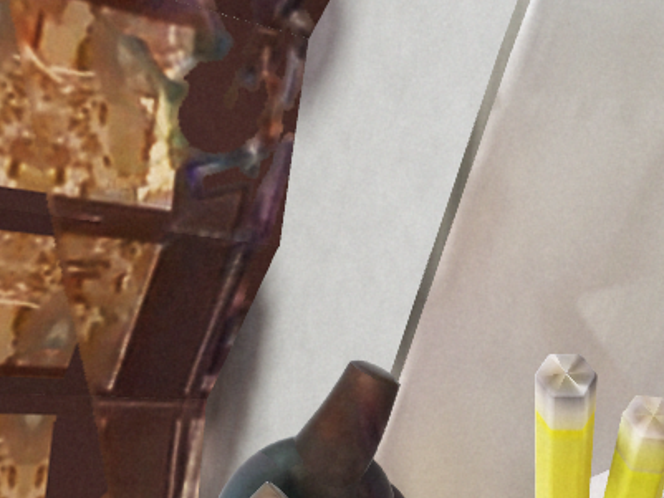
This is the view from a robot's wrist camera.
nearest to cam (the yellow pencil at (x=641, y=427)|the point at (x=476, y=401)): the yellow pencil at (x=641, y=427)
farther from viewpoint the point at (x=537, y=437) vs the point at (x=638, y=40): the point at (x=638, y=40)
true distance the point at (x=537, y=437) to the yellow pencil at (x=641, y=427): 1.4 cm
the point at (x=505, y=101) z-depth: 42.8 cm
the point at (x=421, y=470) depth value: 45.0 cm
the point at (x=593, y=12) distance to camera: 38.4 cm
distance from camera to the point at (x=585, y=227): 37.5 cm
